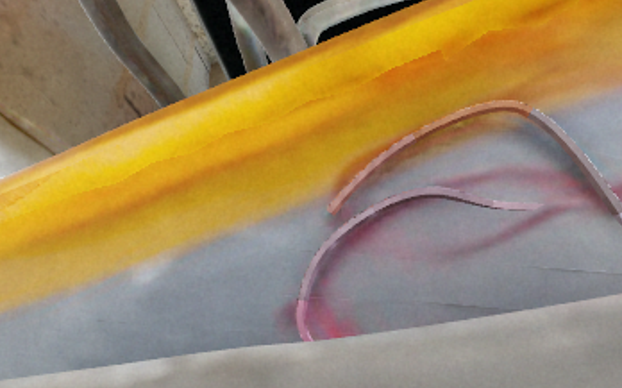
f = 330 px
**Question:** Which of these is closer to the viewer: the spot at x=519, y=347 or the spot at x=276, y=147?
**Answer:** the spot at x=519, y=347

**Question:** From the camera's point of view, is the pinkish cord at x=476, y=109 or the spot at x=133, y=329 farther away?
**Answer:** the spot at x=133, y=329

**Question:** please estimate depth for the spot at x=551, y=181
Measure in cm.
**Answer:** 8.6 cm

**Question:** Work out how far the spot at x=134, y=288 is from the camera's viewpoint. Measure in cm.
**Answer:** 13.2 cm

